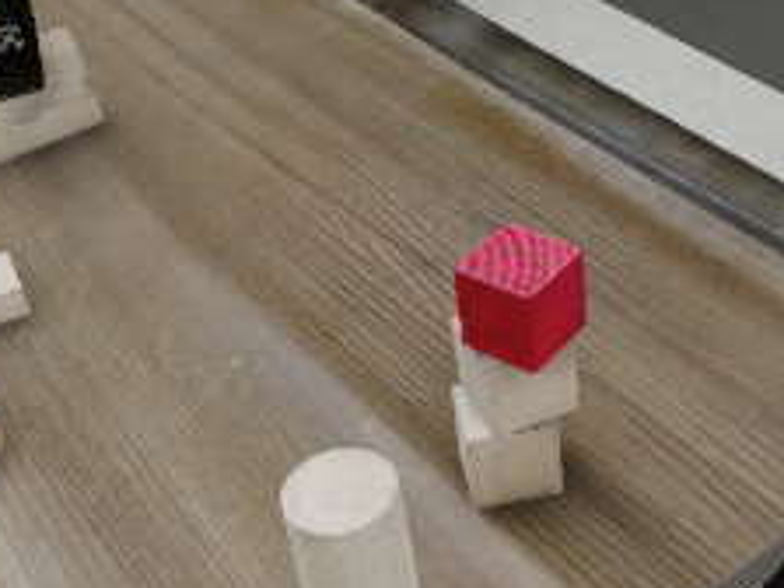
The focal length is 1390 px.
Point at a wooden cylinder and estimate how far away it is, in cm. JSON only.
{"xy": [334, 488], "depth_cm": 34.5}
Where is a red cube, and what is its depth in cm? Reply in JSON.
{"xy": [533, 271], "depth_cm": 41.2}
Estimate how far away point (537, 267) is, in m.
0.413
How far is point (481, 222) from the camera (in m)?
0.590
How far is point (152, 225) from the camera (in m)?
0.607
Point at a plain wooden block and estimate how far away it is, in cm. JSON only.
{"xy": [526, 470], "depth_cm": 45.3}
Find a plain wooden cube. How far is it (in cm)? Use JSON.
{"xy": [502, 407], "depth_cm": 43.4}
